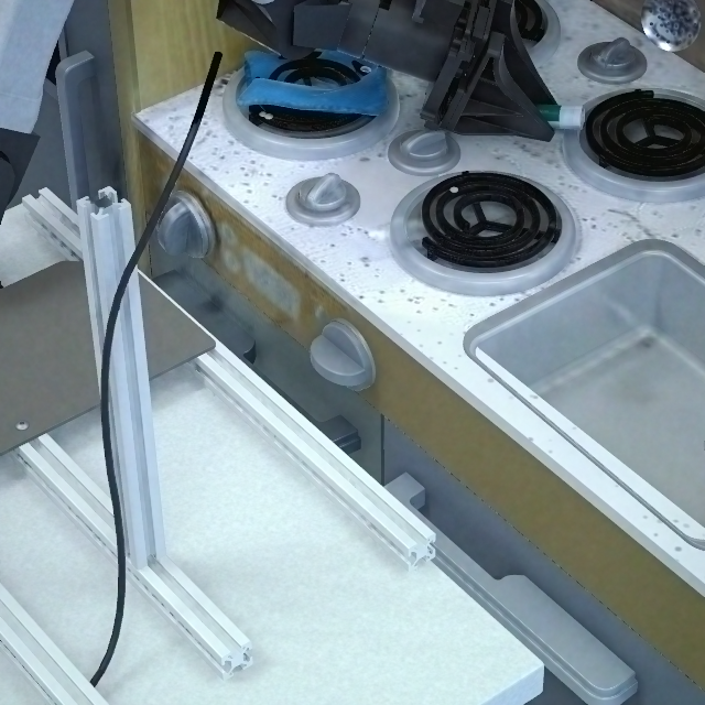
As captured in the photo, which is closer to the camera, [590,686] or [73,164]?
[590,686]

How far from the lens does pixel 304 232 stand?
1580mm

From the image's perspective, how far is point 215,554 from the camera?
4.195 ft

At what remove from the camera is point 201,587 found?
1.259 meters

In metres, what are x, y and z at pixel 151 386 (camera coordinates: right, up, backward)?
(-0.127, -0.021, -1.389)

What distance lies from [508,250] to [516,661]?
1.321 feet

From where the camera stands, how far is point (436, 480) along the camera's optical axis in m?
1.549

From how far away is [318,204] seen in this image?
5.207 feet

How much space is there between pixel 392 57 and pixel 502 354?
0.783ft

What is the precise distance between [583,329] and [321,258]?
0.192 m

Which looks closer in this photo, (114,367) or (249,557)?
(114,367)

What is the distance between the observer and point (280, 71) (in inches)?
67.02

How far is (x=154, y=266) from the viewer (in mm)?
1786

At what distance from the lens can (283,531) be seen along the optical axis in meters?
1.292

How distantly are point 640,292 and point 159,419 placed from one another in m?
0.394

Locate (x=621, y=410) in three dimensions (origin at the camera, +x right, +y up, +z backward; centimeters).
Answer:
(18.7, -4.0, -153.4)

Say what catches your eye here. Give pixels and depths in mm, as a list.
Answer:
- blue cloth [372,100]: 1657 mm
- stove knob [615,57]: 1721 mm
- panel knob [179,215]: 1665 mm
- silver slotted ladle [657,4]: 1666 mm

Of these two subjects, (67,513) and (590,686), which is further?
(590,686)
